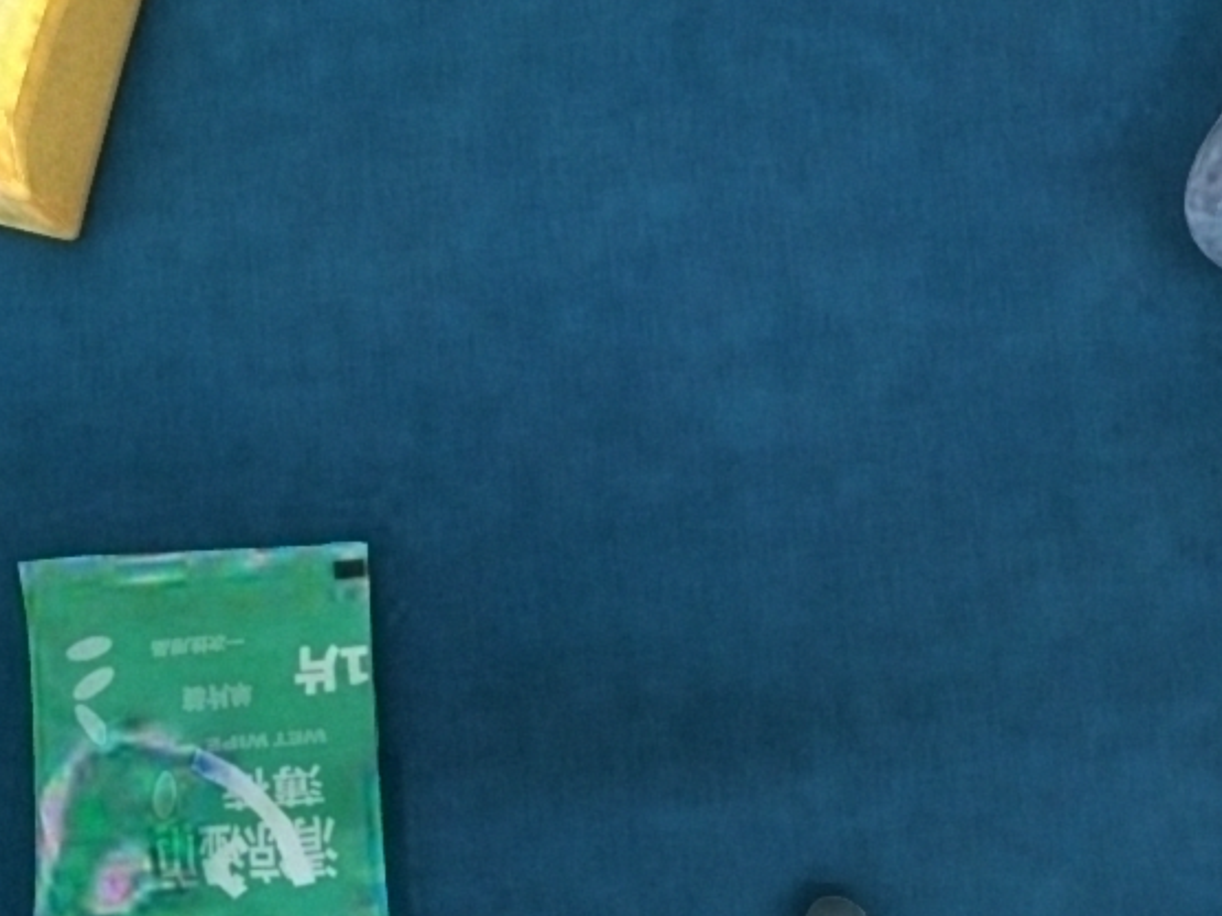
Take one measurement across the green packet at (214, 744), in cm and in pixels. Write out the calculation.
Physical size ≈ 8.6 cm
Edges: (35, 753), (378, 737)
Size in the image = √((378 - 35)² + (753 - 737)²) = 343 px
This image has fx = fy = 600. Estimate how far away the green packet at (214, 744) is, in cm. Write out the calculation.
Depth = focal length × physical size / size in the image = 600 × 8.6 / 343 = 15.0 cm
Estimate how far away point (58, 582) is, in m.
0.15
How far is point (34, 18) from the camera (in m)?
0.14
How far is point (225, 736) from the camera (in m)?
0.15
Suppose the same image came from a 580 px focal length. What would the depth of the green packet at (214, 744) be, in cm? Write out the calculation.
Depth = focal length × physical size / size in the image = 580 × 8.6 / 343 = 14.5 cm
